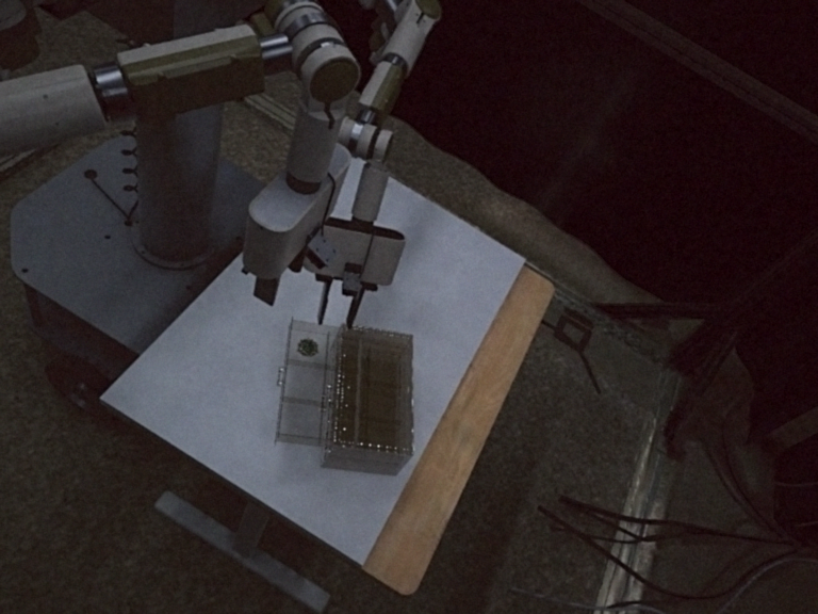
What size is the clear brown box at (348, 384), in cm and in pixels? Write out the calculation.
Actual size ≈ 24.9 cm
Edge pixels: (339, 469), (356, 325)
Size in pixels = √((356 − 339)² + (469 − 325)²) = 145 px
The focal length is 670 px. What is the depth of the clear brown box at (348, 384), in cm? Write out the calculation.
Depth = focal length × actual size / size in pixels = 670 × 24.9 / 145 = 115.1 cm
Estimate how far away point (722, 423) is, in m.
2.229
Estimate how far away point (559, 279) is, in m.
2.335
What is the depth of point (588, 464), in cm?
199.2
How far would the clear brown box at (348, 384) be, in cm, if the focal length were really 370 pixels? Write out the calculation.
Depth = focal length × actual size / size in pixels = 370 × 24.9 / 145 = 63.5 cm
